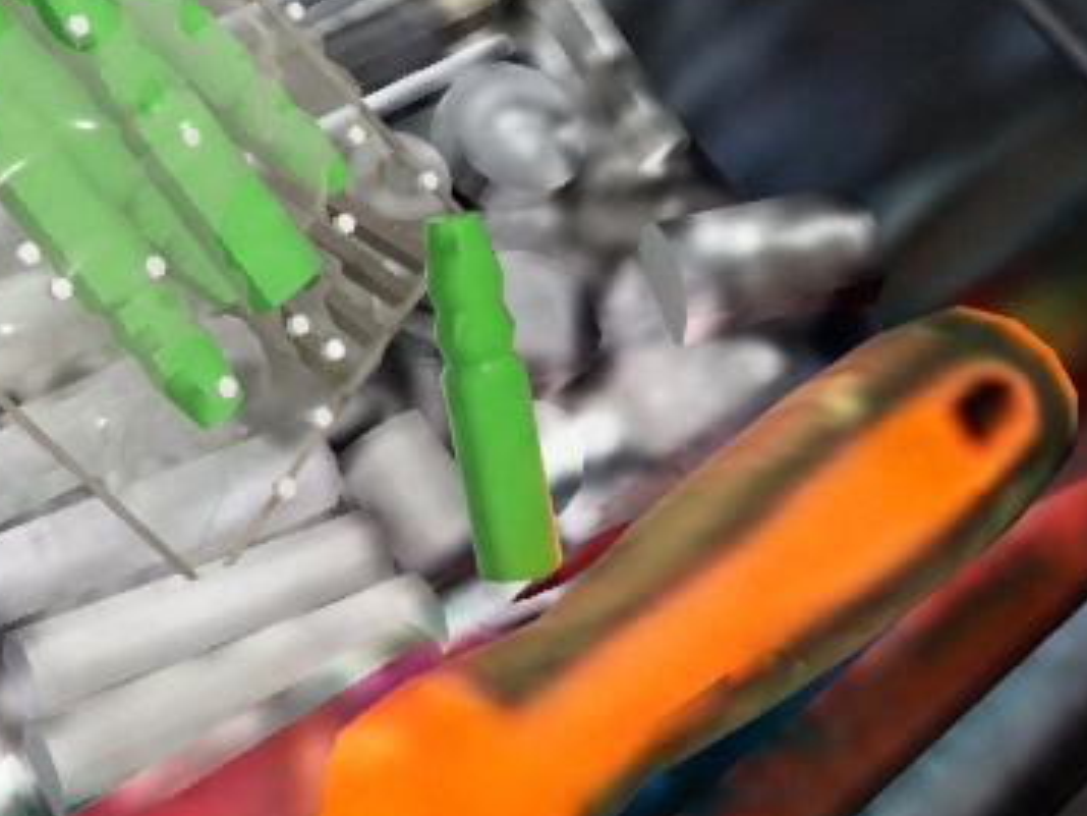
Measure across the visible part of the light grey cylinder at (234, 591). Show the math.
True size ≈ 3.0 cm
Edges: (12, 680), (384, 532)
Apparent size = √((384 − 12)² + (680 − 532)²) = 400 px
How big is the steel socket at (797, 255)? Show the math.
True size ≈ 2.1 cm
Edges: (652, 287), (882, 237)
Apparent size = √((882 − 652)² + (287 − 237)²) = 235 px
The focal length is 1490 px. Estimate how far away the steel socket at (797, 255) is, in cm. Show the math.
Depth = focal length × true size ÷ apparent size = 1490 × 2.1 ÷ 235 = 13.3 cm
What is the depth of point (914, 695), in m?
0.09
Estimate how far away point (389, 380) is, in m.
0.13
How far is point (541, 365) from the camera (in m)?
0.14
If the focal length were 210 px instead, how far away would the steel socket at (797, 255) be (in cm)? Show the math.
Depth = focal length × true size ÷ apparent size = 210 × 2.1 ÷ 235 = 1.9 cm
